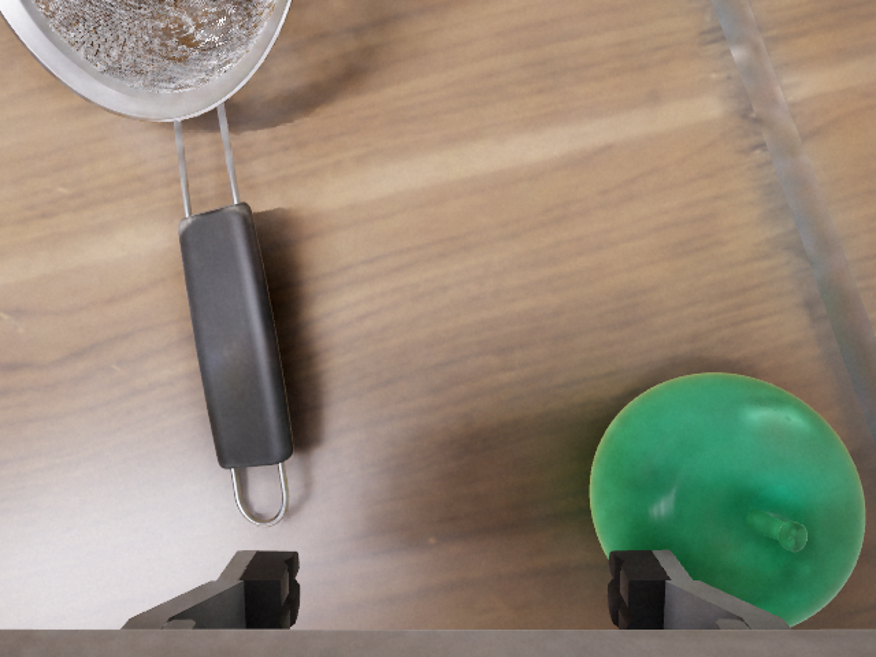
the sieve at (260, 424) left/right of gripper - left
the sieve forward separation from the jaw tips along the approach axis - 5.7 centimetres
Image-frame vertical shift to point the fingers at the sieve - up
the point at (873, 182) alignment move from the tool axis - 16.2 centimetres right / 10.7 centimetres up
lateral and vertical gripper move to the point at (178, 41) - 10.8 centimetres left / 16.3 centimetres up
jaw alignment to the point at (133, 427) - 11.6 centimetres left / 1.7 centimetres up
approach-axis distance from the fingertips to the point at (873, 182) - 9.6 centimetres
